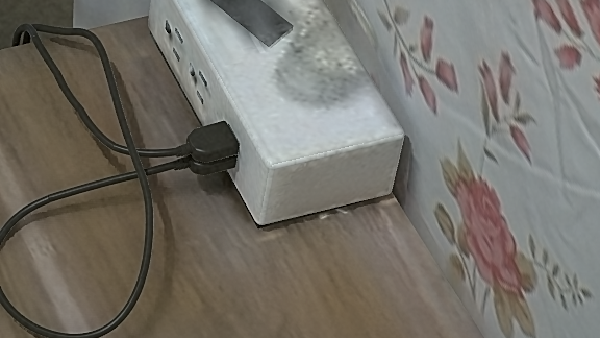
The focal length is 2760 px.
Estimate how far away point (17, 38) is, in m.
1.356
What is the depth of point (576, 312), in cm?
116.4
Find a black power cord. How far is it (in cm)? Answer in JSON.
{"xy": [136, 161], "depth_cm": 125.6}
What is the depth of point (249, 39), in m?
1.304
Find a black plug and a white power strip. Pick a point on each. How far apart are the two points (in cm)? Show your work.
Black plug: pixel (222, 138), depth ≈ 127.5 cm
White power strip: pixel (288, 124), depth ≈ 126.9 cm
Gap across the image ≈ 3.1 cm
Depth gap = 127.5 − 126.9 = 0.6 cm
Straight-line distance = √(gap across the image² + depth gap²) = √(3.1² + 0.6²) = 3.2 cm
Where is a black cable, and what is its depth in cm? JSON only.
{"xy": [57, 73], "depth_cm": 130.8}
